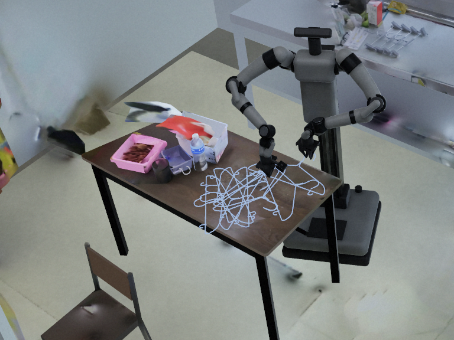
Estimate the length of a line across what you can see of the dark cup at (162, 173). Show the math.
Actual size ≈ 12.6 cm
Opposite edges: (159, 158), (164, 182)
Apparent size = √((164 − 159)² + (182 − 158)²) = 25 px
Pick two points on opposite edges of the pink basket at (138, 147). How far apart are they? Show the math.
Actual size ≈ 23.1 cm
Opposite edges: (125, 169), (154, 137)
Apparent size = √((154 − 125)² + (169 − 137)²) = 43 px
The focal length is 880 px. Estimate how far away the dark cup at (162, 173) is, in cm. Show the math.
Depth = focal length × actual size ÷ apparent size = 880 × 12.6 ÷ 25 = 443.5 cm
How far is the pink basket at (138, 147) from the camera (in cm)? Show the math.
Depth = focal length × actual size ÷ apparent size = 880 × 23.1 ÷ 43 = 472.7 cm
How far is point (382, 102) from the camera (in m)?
4.049
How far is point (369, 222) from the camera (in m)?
4.891
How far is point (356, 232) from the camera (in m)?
4.834
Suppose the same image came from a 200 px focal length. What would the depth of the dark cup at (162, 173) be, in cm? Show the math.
Depth = focal length × actual size ÷ apparent size = 200 × 12.6 ÷ 25 = 100.8 cm
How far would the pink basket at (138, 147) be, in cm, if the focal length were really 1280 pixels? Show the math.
Depth = focal length × actual size ÷ apparent size = 1280 × 23.1 ÷ 43 = 687.6 cm
